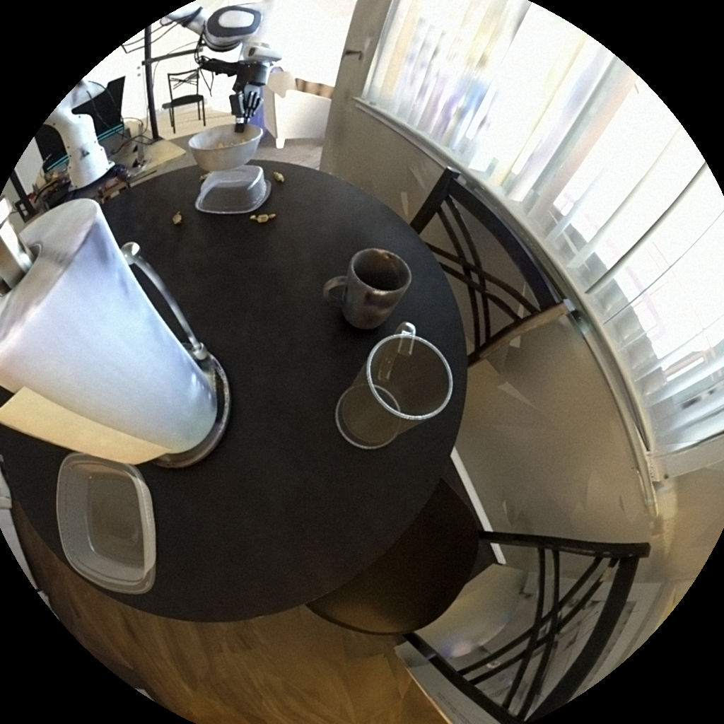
Relative to the camera, the empty clear plastic container at pixel column 111, row 524 sits at a depth of 21.4 centimeters.
For the white bowl at pixel column 225, row 157 versus the chair at pixel column 502, row 338, the deeper object is the chair.
The white paper towel roll at pixel column 64, row 339 and the white bowl at pixel column 225, row 157 sit about 51.7 centimeters from each other.
